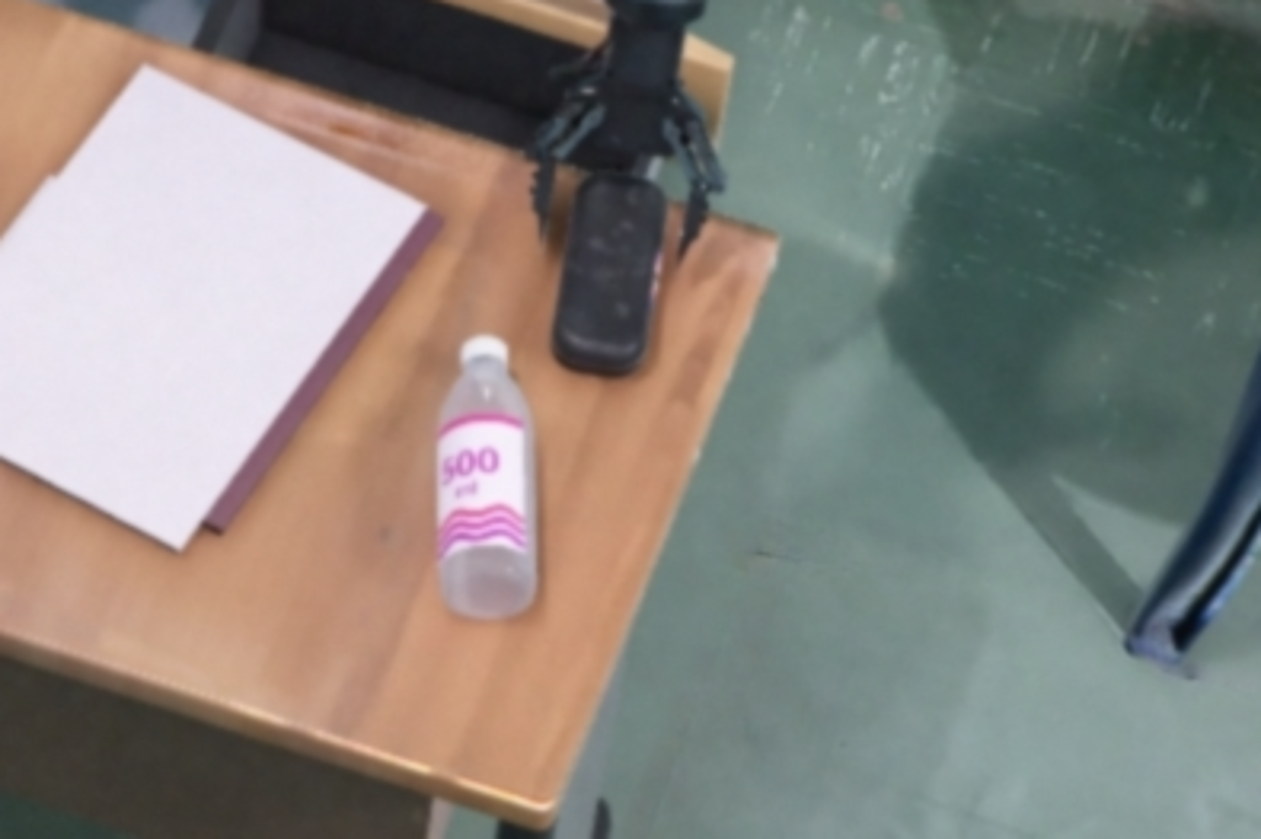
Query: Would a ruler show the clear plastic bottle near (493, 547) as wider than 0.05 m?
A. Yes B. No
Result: A.
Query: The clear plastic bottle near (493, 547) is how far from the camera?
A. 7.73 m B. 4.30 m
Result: B.
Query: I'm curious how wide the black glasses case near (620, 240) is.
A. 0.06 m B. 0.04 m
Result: A.
